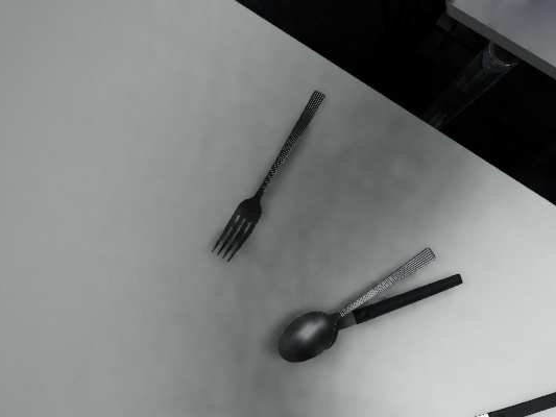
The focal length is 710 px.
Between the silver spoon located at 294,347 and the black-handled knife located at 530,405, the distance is 23 centimeters.
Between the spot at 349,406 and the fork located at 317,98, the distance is 31 centimeters.
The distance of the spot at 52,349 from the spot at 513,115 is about 82 centimeters.
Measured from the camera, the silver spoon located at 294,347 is 68 centimeters away.
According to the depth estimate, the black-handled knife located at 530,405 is 68 centimeters from the camera.
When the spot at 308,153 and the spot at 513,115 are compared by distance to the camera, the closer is the spot at 308,153.
